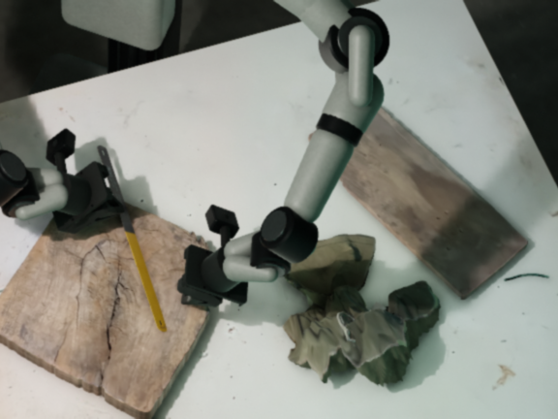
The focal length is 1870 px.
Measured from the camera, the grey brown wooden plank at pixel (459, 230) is 9.5 ft away.
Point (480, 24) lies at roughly 13.0 ft from the camera.
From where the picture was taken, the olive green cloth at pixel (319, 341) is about 8.9 ft away.
